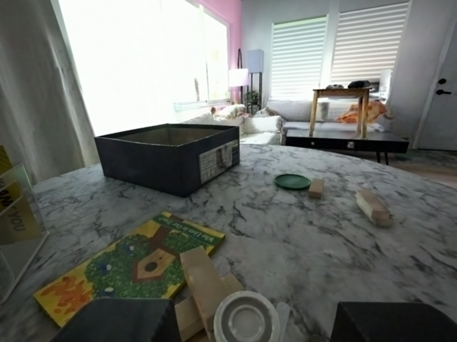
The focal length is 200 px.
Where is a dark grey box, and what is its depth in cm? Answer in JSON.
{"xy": [130, 160], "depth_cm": 49.6}
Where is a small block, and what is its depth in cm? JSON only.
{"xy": [316, 184], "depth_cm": 45.7}
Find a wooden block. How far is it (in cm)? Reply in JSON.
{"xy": [363, 198], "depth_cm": 36.2}
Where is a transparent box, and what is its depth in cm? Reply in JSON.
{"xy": [22, 247], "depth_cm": 27.3}
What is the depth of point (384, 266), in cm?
26.1
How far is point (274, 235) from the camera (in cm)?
32.3
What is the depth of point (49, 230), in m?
0.355
